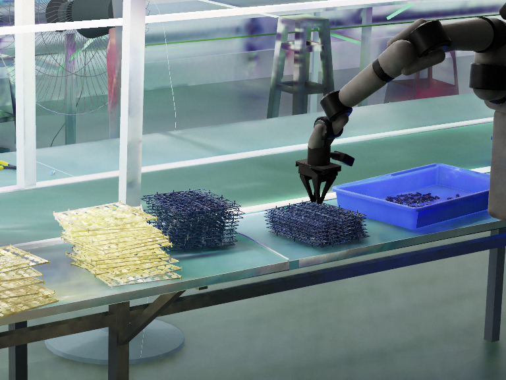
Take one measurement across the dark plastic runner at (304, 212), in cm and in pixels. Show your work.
Real size: about 22.6 cm
Edge pixels: (267, 209), (355, 218)
Size in pixels = sqrt((355 - 267)^2 + (218 - 209)^2) = 88 px
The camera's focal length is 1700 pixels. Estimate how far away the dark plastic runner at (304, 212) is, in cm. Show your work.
Distance from the camera = focal length * real size / size in pixels = 1700 * 22.6 / 88 = 436.6 cm
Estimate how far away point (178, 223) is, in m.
4.043
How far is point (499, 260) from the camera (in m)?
5.825
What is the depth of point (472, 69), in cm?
417.4
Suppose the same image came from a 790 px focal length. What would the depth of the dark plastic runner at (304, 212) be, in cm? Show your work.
Distance from the camera = focal length * real size / size in pixels = 790 * 22.6 / 88 = 202.9 cm
